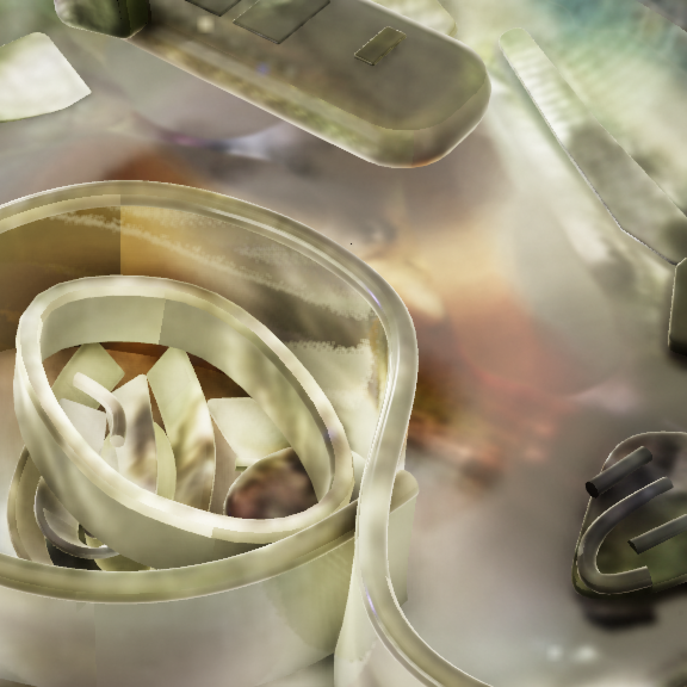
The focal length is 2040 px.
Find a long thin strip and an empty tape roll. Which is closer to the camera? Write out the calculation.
Long thin strip: pixel (631, 204), depth ≈ 45.8 cm
Empty tape roll: pixel (86, 475), depth ≈ 37.0 cm
Comparison: 37.0 < 45.8
Closer: empty tape roll
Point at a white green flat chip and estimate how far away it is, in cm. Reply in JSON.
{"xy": [48, 76], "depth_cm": 48.4}
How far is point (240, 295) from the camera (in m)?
0.41
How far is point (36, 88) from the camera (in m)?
0.48
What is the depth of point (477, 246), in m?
0.46
